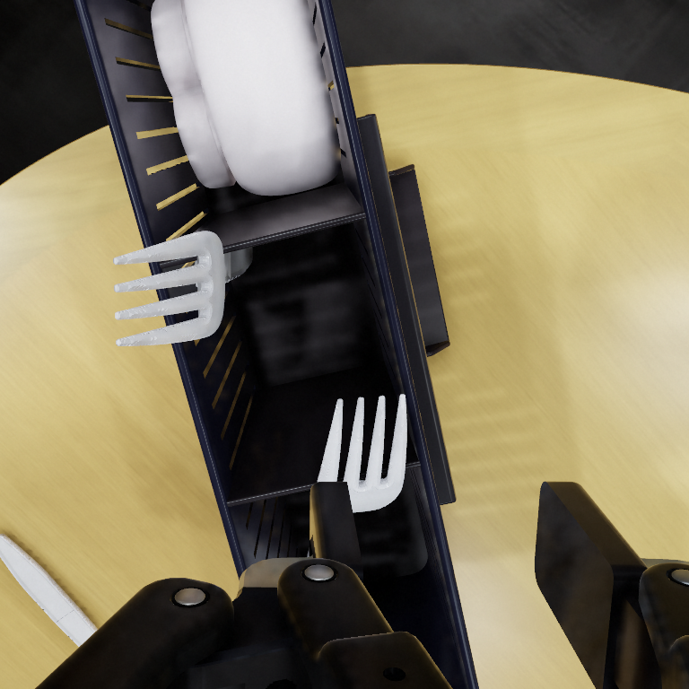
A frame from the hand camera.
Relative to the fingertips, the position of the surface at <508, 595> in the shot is lower.
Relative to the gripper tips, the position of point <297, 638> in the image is lower.
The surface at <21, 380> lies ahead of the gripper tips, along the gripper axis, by 18.0 centimetres.
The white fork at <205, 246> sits 7.9 centimetres from the gripper's fingertips.
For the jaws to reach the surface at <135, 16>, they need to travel 7.8 centimetres to the left, 11.2 centimetres up and 11.5 centimetres forward.
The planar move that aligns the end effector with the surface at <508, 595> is 6.7 centimetres to the right and 11.8 centimetres down.
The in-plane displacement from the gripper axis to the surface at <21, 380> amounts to 14.2 centimetres to the left and 2.2 centimetres down.
